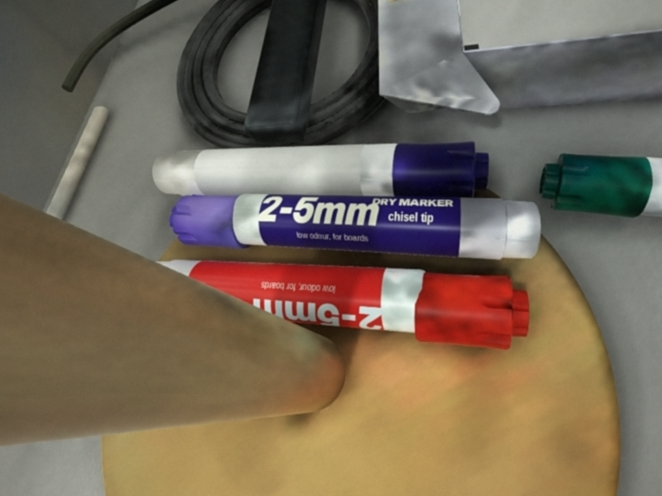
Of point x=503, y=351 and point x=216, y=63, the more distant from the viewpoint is point x=216, y=63.
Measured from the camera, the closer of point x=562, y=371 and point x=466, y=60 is point x=562, y=371.
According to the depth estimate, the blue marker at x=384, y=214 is 11.7 centimeters from the camera.
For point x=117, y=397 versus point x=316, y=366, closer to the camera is point x=117, y=397.
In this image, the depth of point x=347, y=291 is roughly 11.1 centimeters.
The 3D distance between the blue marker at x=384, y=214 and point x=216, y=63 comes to 15.3 centimeters.
